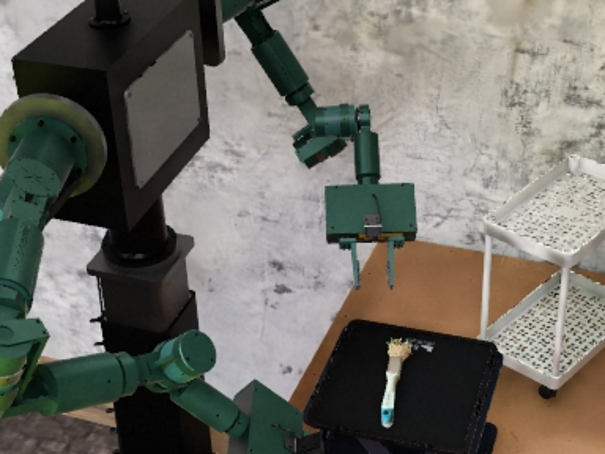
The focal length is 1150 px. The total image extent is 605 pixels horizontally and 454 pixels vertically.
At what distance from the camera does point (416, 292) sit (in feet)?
7.643

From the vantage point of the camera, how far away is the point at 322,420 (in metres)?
1.777

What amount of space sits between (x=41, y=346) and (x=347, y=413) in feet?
2.339

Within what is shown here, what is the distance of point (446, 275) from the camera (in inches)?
93.51

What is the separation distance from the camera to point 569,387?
2085mm

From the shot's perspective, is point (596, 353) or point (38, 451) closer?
point (596, 353)

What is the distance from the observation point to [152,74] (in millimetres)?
1782

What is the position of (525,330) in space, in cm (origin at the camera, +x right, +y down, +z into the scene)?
(41.3, 19.1, 216.6)

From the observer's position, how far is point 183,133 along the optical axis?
1.930 m

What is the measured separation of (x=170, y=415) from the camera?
7.033 feet

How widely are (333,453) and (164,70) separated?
700 millimetres

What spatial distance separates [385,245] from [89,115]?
39.02 inches

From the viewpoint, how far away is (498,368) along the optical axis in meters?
1.875

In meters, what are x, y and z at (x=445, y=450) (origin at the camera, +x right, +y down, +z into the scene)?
(0.210, 0.328, 1.713)

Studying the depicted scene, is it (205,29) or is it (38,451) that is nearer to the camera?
(205,29)

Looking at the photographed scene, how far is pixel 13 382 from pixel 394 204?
920 mm

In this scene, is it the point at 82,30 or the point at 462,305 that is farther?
the point at 462,305
